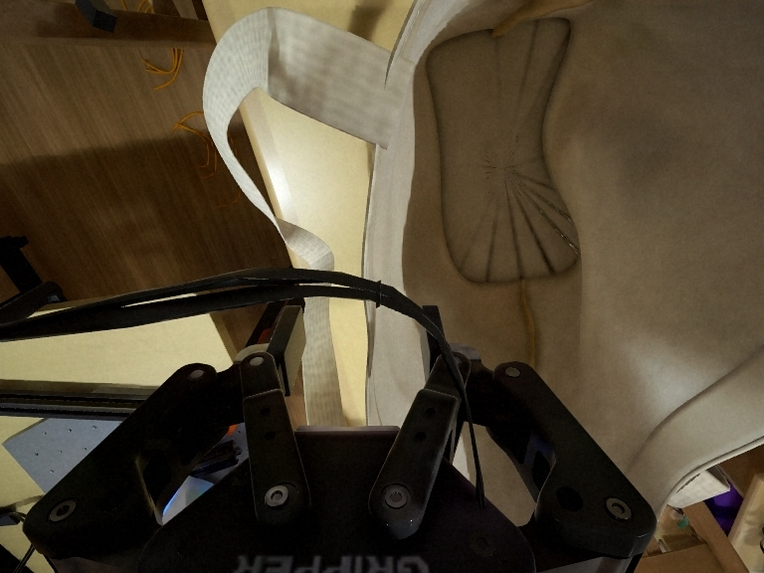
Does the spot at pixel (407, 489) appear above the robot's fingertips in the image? No
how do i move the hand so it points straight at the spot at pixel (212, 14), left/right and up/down Left: 15.6 centimetres, then up: 16.1 centimetres
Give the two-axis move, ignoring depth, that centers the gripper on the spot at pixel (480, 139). Right: 11.7 centimetres, then up: 4.7 centimetres
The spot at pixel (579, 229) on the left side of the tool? No
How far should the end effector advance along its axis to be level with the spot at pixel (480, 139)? ~29.2 centimetres
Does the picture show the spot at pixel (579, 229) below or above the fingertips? Above
